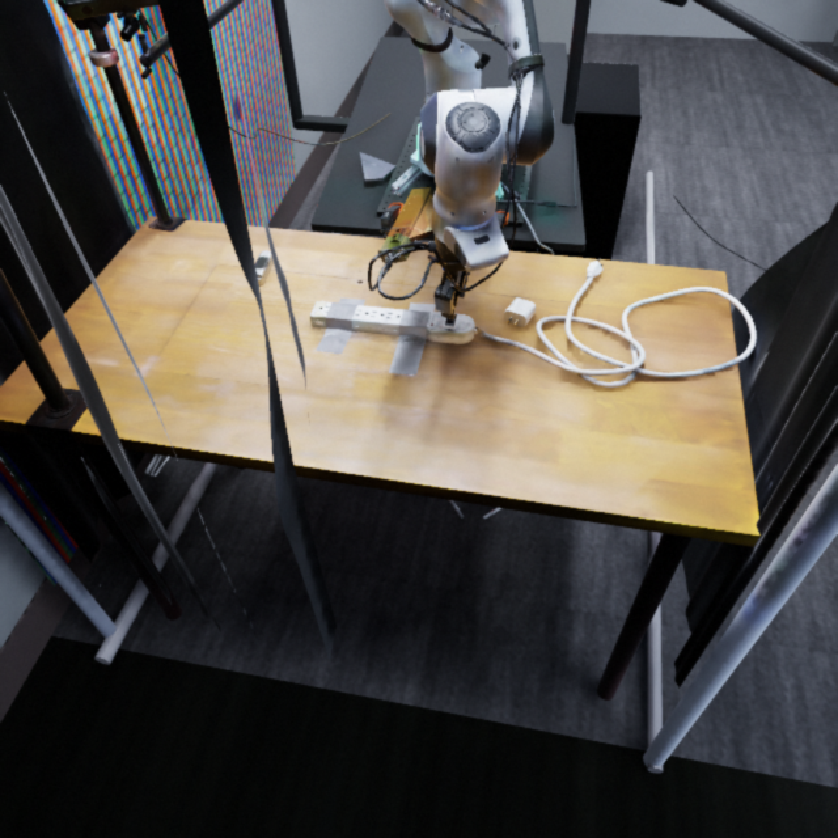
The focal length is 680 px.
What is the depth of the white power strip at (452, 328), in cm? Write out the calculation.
Actual size ≈ 8.8 cm
Edge pixels: (426, 325), (477, 331)
Size in the image = √((477 − 426)² + (331 − 325)²) = 51 px
Distance = focal length × actual size ÷ size in the image = 680 × 8.8 ÷ 51 = 117.3 cm
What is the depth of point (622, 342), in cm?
117.4
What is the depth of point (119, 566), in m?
1.770
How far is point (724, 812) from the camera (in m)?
1.354
